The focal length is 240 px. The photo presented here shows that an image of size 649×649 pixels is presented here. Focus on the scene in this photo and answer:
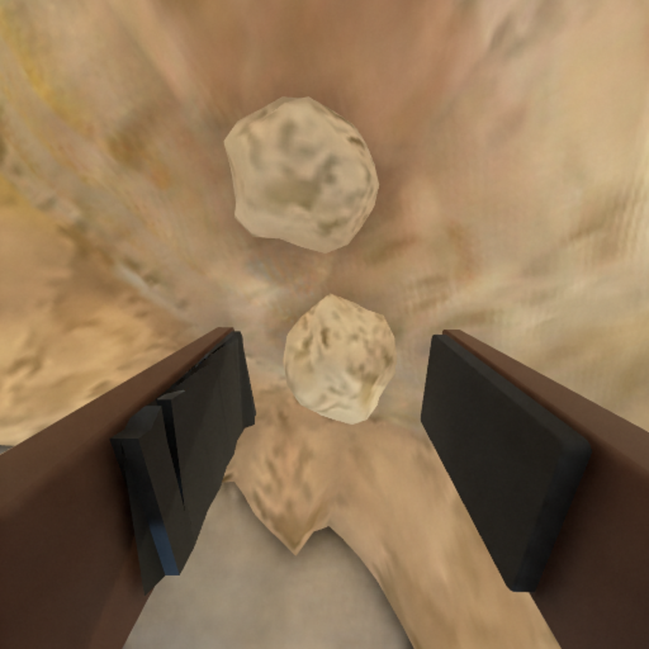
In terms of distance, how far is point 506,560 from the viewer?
3.4cm

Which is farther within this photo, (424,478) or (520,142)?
(424,478)

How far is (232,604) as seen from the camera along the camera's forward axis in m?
0.06

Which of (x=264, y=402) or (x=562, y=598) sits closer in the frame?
(x=562, y=598)

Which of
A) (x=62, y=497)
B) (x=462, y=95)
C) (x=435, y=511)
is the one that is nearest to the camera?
(x=62, y=497)

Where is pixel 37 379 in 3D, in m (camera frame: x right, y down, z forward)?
(-0.076, 0.015, 0.064)

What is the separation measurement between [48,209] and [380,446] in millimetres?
123

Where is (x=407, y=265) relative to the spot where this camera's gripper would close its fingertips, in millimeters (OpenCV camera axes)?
(21, -31, 7)

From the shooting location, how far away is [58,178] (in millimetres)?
63

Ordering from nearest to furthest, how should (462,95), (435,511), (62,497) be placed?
(62,497)
(462,95)
(435,511)

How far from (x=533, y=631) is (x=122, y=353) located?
13.3 cm

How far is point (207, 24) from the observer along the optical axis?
0.138 ft

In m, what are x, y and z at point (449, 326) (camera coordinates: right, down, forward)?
(0.040, 0.001, 0.077)

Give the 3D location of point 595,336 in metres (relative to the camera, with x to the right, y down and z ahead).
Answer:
(0.084, 0.004, 0.076)

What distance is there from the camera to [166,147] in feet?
0.20

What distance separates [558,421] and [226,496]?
94 mm

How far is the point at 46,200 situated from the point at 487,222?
117mm

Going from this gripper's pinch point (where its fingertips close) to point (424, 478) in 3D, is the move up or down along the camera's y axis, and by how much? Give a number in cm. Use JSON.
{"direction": "down", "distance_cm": 3.7}

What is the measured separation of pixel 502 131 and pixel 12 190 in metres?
0.12

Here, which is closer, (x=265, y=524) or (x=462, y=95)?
(x=462, y=95)

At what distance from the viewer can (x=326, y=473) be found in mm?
84

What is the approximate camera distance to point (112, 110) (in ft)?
0.19

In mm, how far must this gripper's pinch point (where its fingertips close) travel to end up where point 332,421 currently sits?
32

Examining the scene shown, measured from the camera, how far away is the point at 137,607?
0.102 feet

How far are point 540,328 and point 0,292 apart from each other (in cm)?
15.3

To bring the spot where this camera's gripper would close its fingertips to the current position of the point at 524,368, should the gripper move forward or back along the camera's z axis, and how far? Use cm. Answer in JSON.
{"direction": "back", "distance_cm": 2.4}

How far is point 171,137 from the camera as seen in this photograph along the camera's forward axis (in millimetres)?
61
